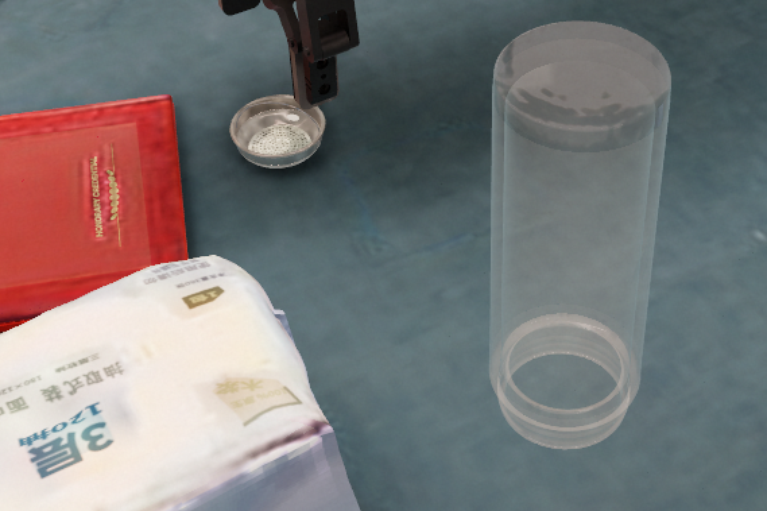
the clear cylindrical container width across: 7 centimeters
lens-to-clear cylindrical container distance: 58 centimeters
